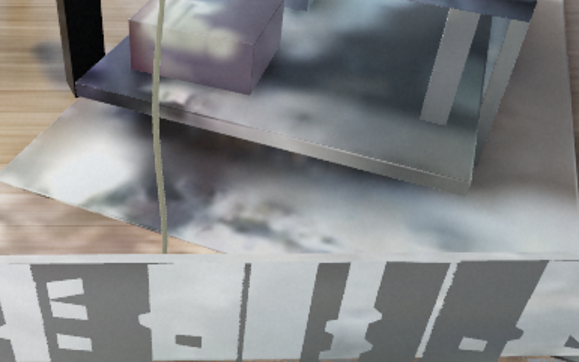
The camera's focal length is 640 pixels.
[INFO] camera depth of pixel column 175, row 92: 77 cm.
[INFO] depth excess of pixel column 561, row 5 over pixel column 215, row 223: 56 cm.
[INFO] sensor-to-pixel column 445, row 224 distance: 77 cm.
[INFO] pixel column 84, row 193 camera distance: 74 cm.
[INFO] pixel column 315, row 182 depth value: 81 cm.
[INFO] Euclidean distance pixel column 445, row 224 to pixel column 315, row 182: 16 cm.
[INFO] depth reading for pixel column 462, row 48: 70 cm.
